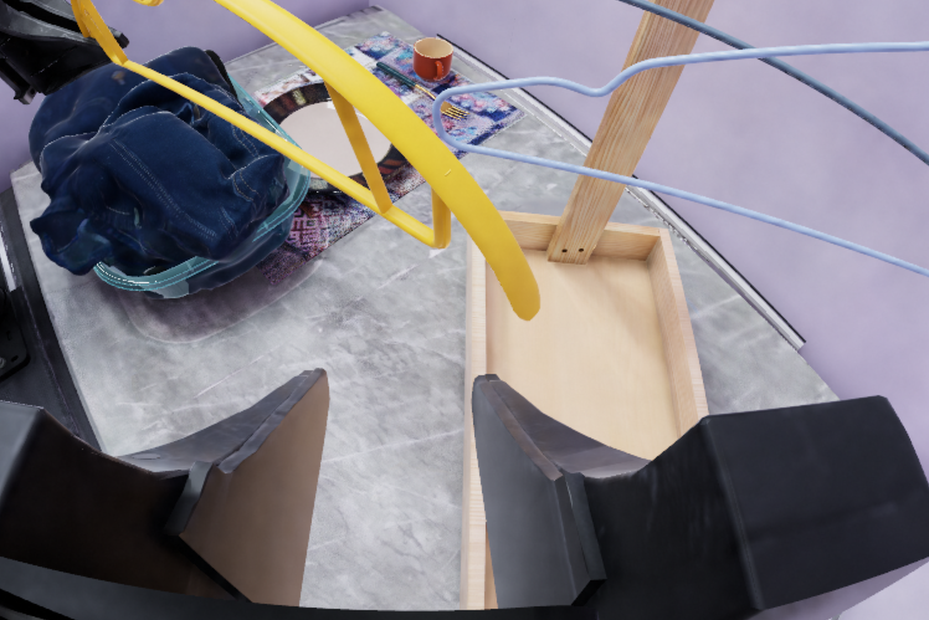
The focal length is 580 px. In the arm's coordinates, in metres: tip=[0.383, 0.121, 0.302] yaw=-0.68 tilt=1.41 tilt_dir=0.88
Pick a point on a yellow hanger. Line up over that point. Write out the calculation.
Yellow hanger: at (499, 245)
Spot straight below the gripper: (388, 565)
Error right in the picture ≈ 0.027 m
Error up in the picture ≈ 0.036 m
Picture right, in the arm's axes = (cos(yaw), sin(yaw)) = (cos(-0.68), sin(-0.68)) = (0.778, -0.629)
Picture up, in the arm's axes = (-sin(yaw), cos(yaw)) = (0.629, 0.778)
Move = error right * picture right + error up * picture up = 0.027 * (0.778, -0.629) + 0.036 * (0.629, 0.778) = (0.044, 0.011) m
New position = tip + move = (0.383, 0.121) + (0.044, 0.011) = (0.427, 0.132) m
Distance to move = sqrt(0.044^2 + 0.011^2) = 0.045 m
Already lined up (within 0.02 m)? 0.045 >= 0.02, so no
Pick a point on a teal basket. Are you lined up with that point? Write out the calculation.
Teal basket: at (176, 275)
Spot straight below the gripper: (388, 565)
Error right in the picture ≈ -0.207 m
Error up in the picture ≈ 0.238 m
Picture right, in the arm's axes = (cos(yaw), sin(yaw)) = (cos(-0.68), sin(-0.68)) = (0.778, -0.629)
Picture up, in the arm's axes = (-sin(yaw), cos(yaw)) = (0.629, 0.778)
Move = error right * picture right + error up * picture up = -0.207 * (0.778, -0.629) + 0.238 * (0.629, 0.778) = (-0.011, 0.315) m
New position = tip + move = (0.383, 0.121) + (-0.011, 0.315) = (0.372, 0.436) m
Distance to move = sqrt((-0.011)^2 + 0.315^2) = 0.315 m
Lined up (within 0.02 m)? 0.315 >= 0.02, so no
